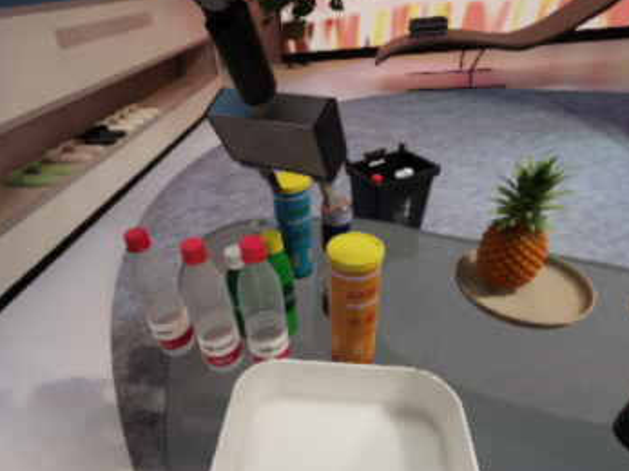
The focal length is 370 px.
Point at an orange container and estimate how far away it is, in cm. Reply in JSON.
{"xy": [345, 326], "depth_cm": 49.0}
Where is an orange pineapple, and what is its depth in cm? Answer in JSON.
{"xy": [524, 247], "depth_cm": 55.9}
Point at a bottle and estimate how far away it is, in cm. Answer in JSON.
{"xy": [254, 283], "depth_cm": 44.6}
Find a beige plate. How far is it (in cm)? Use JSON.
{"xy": [551, 305], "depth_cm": 59.3}
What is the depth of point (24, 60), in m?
1.396
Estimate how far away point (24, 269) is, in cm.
142.8
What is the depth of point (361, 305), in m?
0.461
